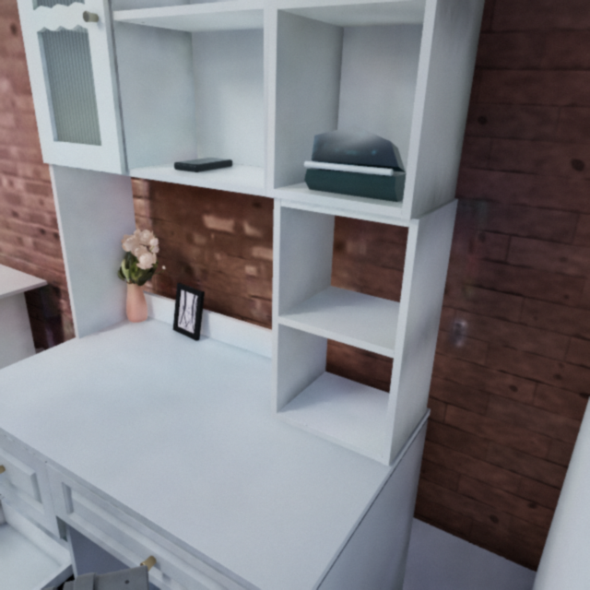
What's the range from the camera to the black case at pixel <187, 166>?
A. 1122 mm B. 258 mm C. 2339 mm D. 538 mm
A

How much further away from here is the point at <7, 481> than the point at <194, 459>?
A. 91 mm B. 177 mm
B

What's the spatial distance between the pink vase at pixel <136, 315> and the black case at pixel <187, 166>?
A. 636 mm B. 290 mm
A

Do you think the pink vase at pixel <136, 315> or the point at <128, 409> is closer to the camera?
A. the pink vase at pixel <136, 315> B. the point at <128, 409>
B

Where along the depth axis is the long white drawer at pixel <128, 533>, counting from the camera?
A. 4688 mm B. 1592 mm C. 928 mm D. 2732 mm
C

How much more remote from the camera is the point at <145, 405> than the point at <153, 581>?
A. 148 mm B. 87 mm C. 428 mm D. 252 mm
D

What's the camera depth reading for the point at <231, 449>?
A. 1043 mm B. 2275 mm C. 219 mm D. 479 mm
A

